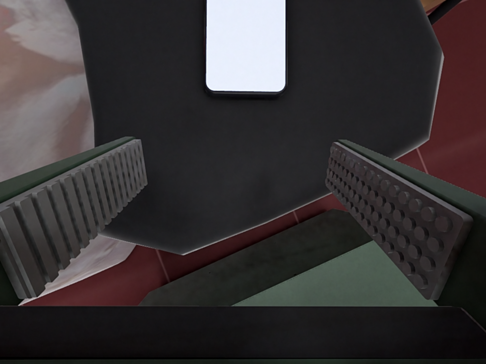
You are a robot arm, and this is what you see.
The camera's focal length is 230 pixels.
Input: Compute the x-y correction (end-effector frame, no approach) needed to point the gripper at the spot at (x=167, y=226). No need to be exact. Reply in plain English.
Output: Aiming the tool tip at the spot at (x=167, y=226) without moving forward requires 6 cm to the left and 8 cm down.
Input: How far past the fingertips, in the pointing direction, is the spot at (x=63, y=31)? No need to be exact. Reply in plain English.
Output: Along where the gripper points, the separation between its tips and the spot at (x=63, y=31) is 18 cm.
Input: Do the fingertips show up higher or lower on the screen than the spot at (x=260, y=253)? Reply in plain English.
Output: The fingertips are higher in the picture.
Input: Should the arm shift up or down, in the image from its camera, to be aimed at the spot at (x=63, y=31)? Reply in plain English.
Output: Aiming the end effector at the spot at (x=63, y=31) requires, in the camera image, a move up.
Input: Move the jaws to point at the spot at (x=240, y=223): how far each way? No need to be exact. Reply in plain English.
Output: The sideways and vertical offset from the gripper's axis to the spot at (x=240, y=223) is 0 cm to the right and 8 cm down.
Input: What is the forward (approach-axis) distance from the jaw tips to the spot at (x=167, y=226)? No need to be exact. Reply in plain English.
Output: Only counting the approach direction, the spot at (x=167, y=226) is forward of the fingertip plane by 5 cm.
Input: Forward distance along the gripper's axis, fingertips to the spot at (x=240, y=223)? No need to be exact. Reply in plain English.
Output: The remaining forward travel before the fingers are even with the spot at (x=240, y=223) is 6 cm.
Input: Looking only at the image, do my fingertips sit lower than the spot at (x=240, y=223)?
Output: No.
